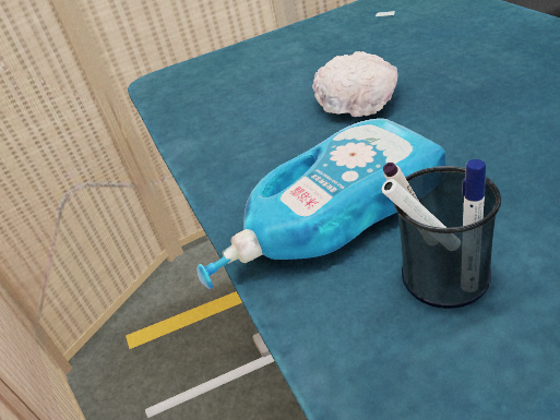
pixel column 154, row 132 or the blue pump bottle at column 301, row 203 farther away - pixel column 154, row 132
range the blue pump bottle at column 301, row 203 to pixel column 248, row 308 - 12.0 centimetres
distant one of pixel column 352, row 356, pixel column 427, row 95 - pixel column 427, row 95
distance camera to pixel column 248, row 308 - 53.3 centimetres
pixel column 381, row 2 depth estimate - 114.2 centimetres
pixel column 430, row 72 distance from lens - 85.4 centimetres
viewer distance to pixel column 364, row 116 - 78.7 centimetres
